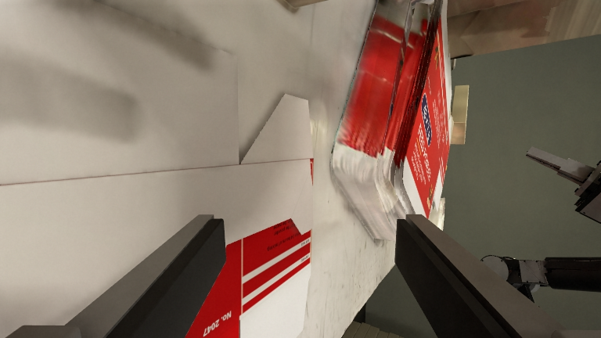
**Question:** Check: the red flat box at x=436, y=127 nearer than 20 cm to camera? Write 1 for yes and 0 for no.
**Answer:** 0

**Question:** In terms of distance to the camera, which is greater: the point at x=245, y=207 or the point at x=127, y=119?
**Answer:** point at x=245, y=207

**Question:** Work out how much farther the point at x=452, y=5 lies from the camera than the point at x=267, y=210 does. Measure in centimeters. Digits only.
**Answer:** 22.7

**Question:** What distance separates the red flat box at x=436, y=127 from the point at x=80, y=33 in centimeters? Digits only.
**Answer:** 40.9

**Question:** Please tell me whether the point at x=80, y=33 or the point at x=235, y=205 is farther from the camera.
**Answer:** point at x=235, y=205

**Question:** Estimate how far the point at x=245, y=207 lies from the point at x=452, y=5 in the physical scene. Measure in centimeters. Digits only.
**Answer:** 43.0

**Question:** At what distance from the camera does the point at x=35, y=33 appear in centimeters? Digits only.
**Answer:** 8.5

